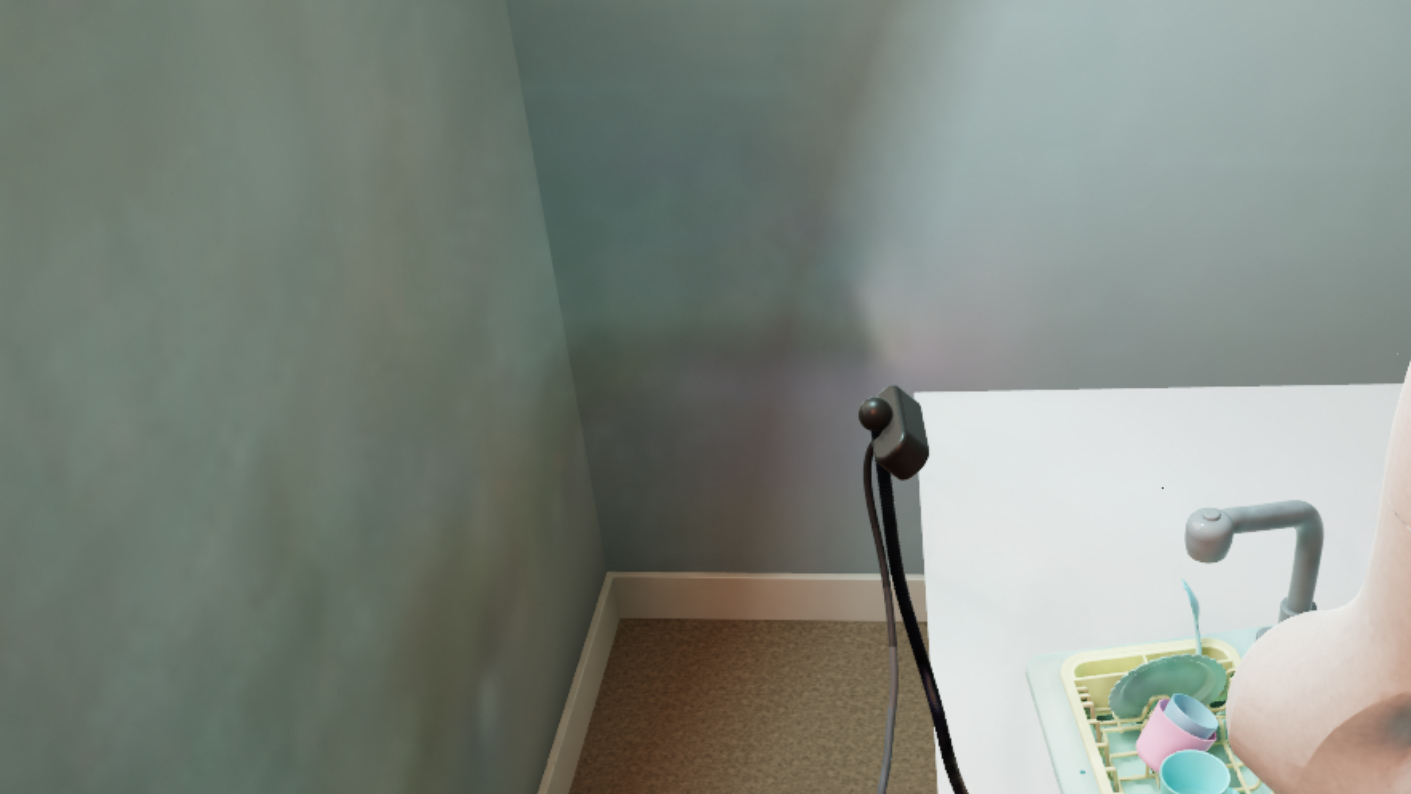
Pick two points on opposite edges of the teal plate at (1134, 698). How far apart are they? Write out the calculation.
Actual size ≈ 8.9 cm
Edge pixels: (1111, 693), (1227, 674)
Size in the image = sqrt((1227 - 1111)^2 + (693 - 674)^2) = 118 px
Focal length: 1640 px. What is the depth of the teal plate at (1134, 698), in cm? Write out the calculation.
Depth = focal length * actual size / size in the image = 1640 * 8.9 / 118 = 123.7 cm
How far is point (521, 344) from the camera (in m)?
2.174
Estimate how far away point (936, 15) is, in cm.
206.3
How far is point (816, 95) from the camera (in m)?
2.140
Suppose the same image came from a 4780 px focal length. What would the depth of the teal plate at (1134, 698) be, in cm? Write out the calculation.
Depth = focal length * actual size / size in the image = 4780 * 8.9 / 118 = 360.5 cm
